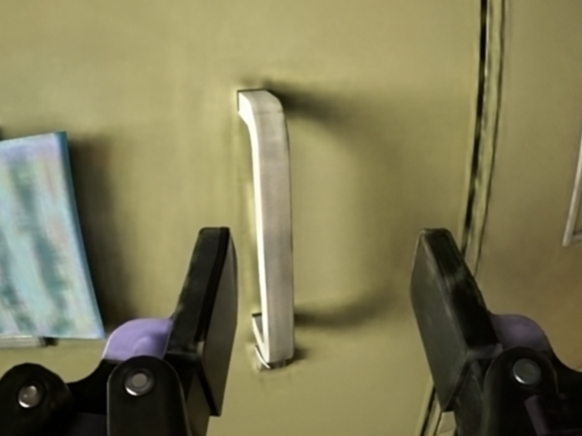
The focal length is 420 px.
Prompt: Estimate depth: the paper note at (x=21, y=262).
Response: ~13 cm

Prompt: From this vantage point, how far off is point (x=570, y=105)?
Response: ~17 cm

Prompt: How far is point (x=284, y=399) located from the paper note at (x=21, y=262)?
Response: ~13 cm

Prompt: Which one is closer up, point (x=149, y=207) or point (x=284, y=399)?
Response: point (x=149, y=207)

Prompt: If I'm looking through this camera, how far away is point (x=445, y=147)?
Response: ~16 cm

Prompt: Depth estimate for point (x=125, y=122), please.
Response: ~12 cm

